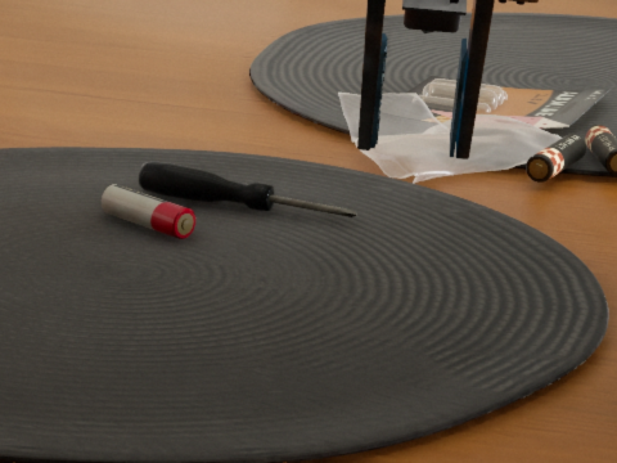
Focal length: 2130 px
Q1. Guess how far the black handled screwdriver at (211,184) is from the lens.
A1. around 39.0 inches

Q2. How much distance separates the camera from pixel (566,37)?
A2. around 54.3 inches

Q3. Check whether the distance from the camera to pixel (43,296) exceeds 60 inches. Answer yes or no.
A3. no

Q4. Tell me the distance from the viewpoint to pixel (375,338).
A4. around 32.8 inches

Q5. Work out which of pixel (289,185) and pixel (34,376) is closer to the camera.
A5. pixel (34,376)

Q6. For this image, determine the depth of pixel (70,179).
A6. around 40.4 inches

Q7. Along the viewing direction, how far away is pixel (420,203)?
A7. around 39.7 inches

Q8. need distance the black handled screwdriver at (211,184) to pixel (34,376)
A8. around 9.0 inches

